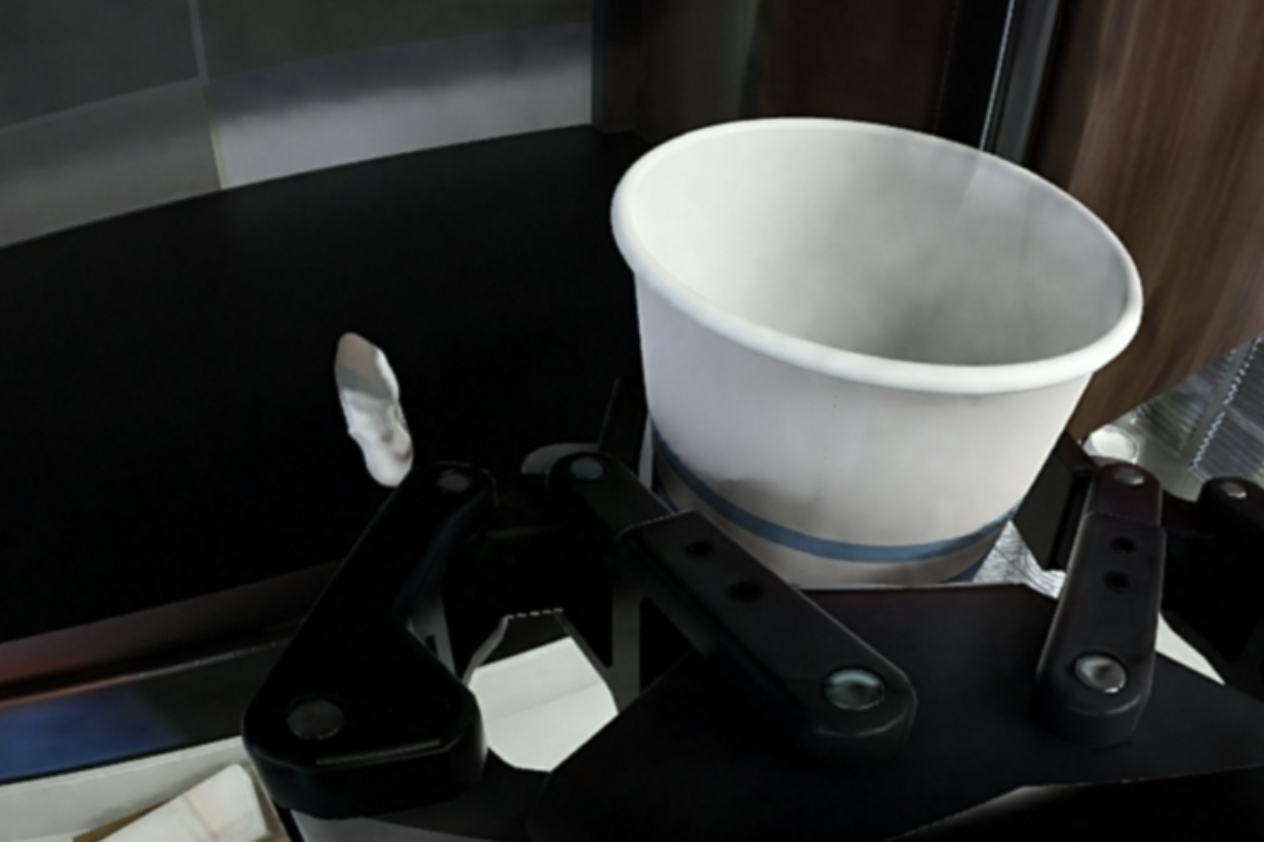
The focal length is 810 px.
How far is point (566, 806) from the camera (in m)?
0.06
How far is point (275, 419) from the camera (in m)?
0.26
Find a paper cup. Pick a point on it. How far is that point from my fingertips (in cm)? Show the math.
Where the fingertips would meet: pixel (822, 410), depth ≈ 17.0 cm
Paper cup: pixel (846, 318), depth ≈ 18.0 cm
Ahead = object depth − fingertip depth = 18.0 − 17.0 = 1.0 cm
Right of the fingertips ≈ 0.7 cm
Down from the fingertips ≈ -2.0 cm
Total distance = √(ahead² + right² + down²) = √(1.0² + 0.7² + (-2.0)²) = 2.3 cm
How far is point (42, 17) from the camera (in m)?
0.31
